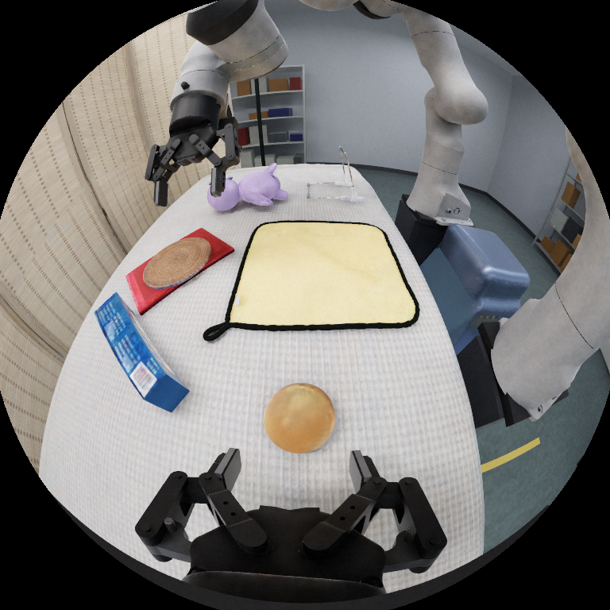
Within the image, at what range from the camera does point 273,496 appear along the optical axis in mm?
158

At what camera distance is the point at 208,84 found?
0.552ft

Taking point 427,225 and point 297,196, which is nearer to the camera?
point 427,225

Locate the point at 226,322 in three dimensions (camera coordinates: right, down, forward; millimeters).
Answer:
(-109, 25, 291)

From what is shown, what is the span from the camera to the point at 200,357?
0.861 ft

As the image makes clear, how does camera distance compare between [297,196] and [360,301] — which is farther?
[297,196]

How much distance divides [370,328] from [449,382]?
0.443 ft

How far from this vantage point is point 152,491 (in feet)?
0.464

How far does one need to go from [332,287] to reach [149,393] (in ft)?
0.930

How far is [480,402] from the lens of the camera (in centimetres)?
23.8

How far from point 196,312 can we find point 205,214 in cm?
37.1

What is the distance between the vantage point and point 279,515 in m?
0.070

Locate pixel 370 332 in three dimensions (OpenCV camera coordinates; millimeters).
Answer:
(89, 37, 286)

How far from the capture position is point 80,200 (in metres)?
0.385

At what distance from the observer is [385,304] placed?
30.9cm

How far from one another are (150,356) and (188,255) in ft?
0.824

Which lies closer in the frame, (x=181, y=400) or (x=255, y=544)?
(x=255, y=544)
